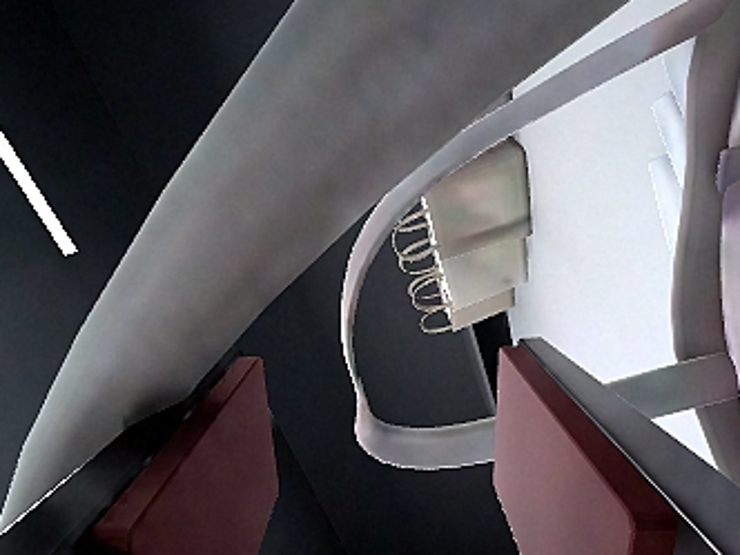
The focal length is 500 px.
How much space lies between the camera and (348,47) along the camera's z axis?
1.23 inches

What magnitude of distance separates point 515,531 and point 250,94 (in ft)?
0.191

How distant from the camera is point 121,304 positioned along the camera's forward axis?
0.037 meters

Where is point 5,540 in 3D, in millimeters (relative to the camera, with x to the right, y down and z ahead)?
(-24, 18, 30)

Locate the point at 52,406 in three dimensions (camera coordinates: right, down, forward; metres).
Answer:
(-0.027, 0.012, 0.041)

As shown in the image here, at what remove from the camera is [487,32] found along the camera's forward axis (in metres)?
0.035

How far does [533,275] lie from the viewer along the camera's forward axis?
1791mm

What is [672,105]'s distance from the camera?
0.712 metres

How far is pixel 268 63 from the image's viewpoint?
32 millimetres

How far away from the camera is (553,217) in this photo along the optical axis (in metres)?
1.407

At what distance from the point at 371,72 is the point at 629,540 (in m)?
0.035

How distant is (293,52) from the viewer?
0.031m

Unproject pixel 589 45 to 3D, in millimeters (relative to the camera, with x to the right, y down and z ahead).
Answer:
(378, -363, 973)

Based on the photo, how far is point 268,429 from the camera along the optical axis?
0.236ft
